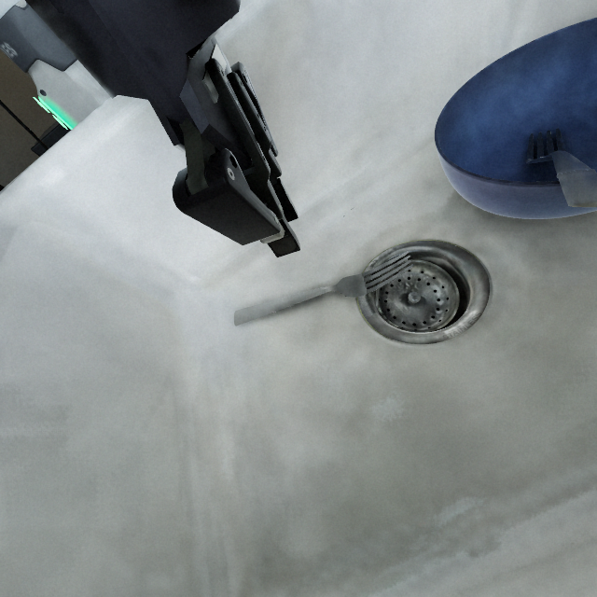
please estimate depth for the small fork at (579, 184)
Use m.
0.139 metres.
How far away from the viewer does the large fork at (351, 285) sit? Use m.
0.267 metres.
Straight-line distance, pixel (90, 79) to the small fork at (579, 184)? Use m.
0.532 metres.
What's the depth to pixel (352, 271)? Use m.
0.278 metres.
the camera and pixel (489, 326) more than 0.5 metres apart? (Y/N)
N.
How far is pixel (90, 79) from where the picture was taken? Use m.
0.339 metres.
